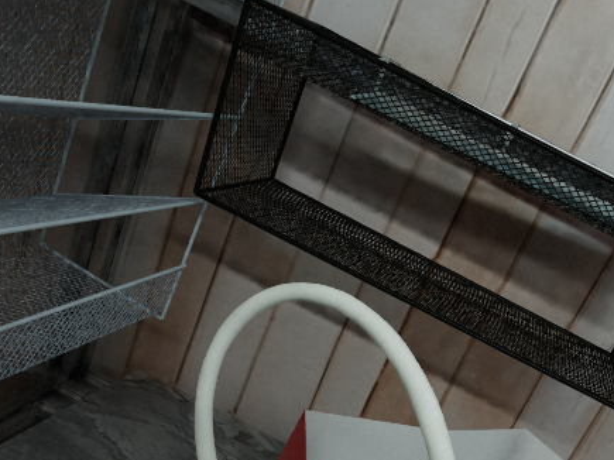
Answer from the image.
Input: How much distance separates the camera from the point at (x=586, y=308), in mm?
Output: 482 mm
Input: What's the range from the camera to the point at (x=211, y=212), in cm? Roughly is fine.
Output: 60 cm
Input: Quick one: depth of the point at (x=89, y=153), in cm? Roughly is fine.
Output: 58 cm
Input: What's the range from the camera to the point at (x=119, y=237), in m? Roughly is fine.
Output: 0.63 m
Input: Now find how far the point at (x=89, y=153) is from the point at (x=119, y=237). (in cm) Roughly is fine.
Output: 9 cm
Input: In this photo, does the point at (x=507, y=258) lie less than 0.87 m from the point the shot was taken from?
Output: yes
